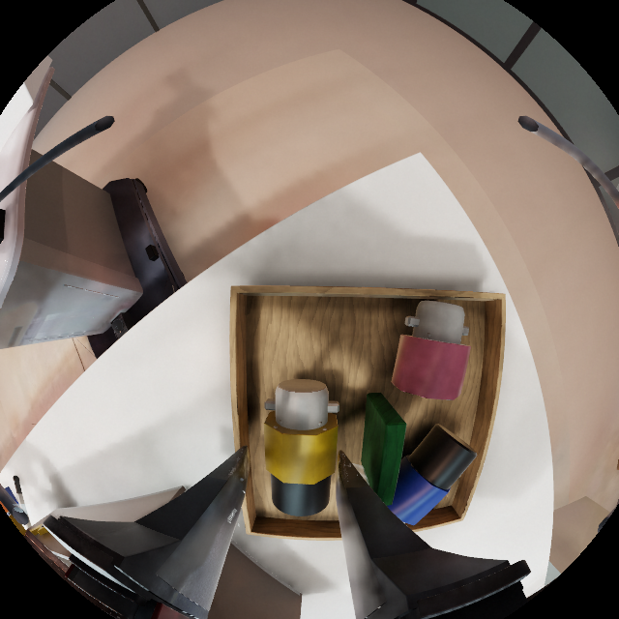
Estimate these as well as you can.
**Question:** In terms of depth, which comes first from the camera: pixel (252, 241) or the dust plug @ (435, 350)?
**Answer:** the dust plug @ (435, 350)

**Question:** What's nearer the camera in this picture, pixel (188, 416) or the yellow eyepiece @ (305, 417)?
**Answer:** the yellow eyepiece @ (305, 417)

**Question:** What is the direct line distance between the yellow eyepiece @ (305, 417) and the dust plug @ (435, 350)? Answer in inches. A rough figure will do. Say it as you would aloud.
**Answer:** two inches

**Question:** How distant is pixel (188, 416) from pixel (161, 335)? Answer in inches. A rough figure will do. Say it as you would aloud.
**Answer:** two inches

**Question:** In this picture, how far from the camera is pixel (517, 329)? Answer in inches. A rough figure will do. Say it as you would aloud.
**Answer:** five inches

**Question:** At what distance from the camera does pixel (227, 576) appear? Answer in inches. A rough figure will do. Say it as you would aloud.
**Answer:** three inches

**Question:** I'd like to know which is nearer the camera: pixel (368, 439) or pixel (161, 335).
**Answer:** pixel (368, 439)

